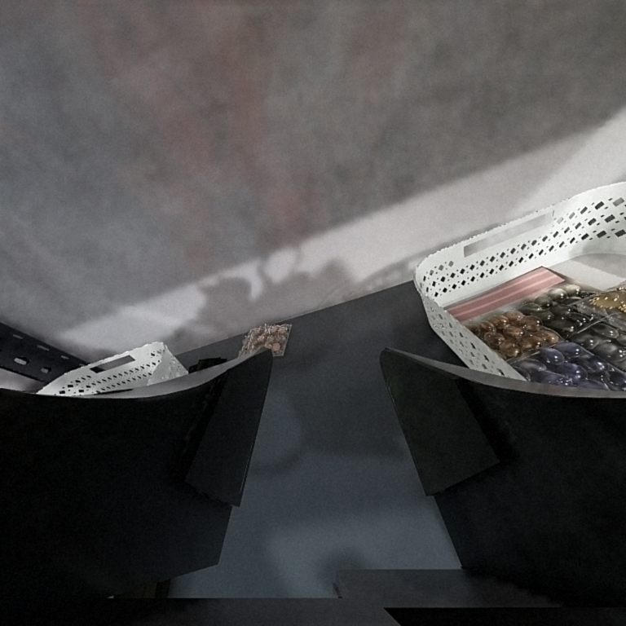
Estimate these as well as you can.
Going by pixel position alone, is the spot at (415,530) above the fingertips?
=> No.
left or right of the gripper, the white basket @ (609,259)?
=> It's right for the white basket @ (609,259).
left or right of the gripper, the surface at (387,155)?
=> It's right for the surface at (387,155).
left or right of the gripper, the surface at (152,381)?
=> It's left for the surface at (152,381).
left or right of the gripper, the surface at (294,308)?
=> It's left for the surface at (294,308).
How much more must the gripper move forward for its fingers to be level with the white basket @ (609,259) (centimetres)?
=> The white basket @ (609,259) is 12.6 cm ahead.
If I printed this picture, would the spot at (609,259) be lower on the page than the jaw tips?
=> No.
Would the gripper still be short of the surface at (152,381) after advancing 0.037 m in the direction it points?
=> yes
